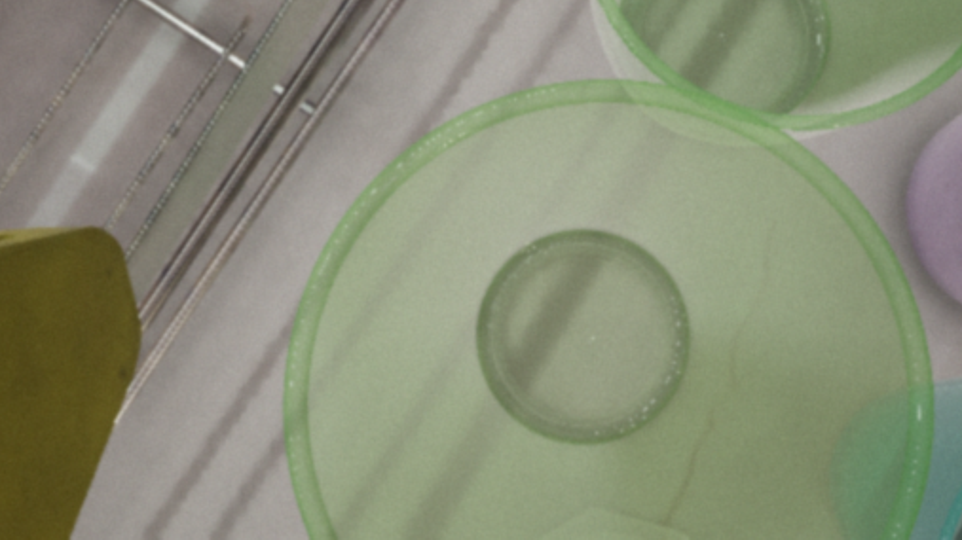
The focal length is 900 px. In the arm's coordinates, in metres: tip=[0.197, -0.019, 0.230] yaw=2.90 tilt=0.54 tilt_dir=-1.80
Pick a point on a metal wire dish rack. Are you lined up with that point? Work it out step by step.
Metal wire dish rack: pixel (359, 0)
Spot straight below the gripper: (581, 277)
Gap right in the image ~ -0.044 m
Gap up in the image ~ 0.053 m
Image right, in the arm's axes = (cos(yaw), sin(yaw)) = (cos(2.90), sin(2.90)) = (-0.971, 0.239)
Image up, in the arm's axes = (-sin(yaw), cos(yaw)) = (-0.239, -0.971)
Move = gap right * image right + gap up * image up = -0.044 * (-0.971, 0.239) + 0.053 * (-0.239, -0.971) = (0.030, -0.062) m
New position = tip + move = (0.197, -0.019) + (0.030, -0.062) = (0.227, -0.081) m
Distance to move = sqrt(0.030**2 + (-0.062)**2) = 0.069 m
Lined up (within 0.02 m)? 0.069 >= 0.02, so no
